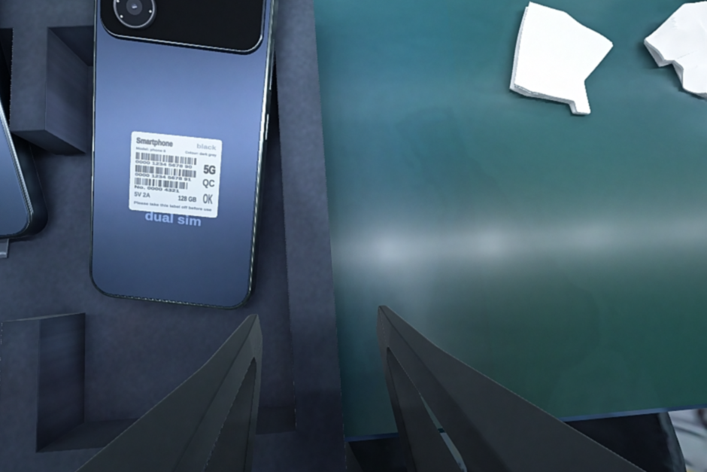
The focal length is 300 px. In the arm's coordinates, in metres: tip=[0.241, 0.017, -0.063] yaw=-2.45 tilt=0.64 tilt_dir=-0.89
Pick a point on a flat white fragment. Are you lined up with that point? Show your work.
Flat white fragment: at (565, 57)
Where the gripper would land if lowered straight down: (318, 318)
Gap right in the image ≈ 0.150 m
Gap up in the image ≈ 0.132 m
Image right, in the arm's axes = (cos(yaw), sin(yaw)) = (cos(-2.45), sin(-2.45)) = (-0.770, -0.638)
Image up, in the arm's axes = (-sin(yaw), cos(yaw)) = (0.638, -0.770)
Move = gap right × image right + gap up × image up = 0.150 × (-0.770, -0.638) + 0.132 × (0.638, -0.770) = (-0.031, -0.197) m
Goal = tip + move = (0.241, 0.017) + (-0.031, -0.197) = (0.210, -0.180) m
Distance to move = √((-0.031)² + (-0.197)²) = 0.199 m
Lined up (within 0.02 m)? 0.199 ≥ 0.02, so no
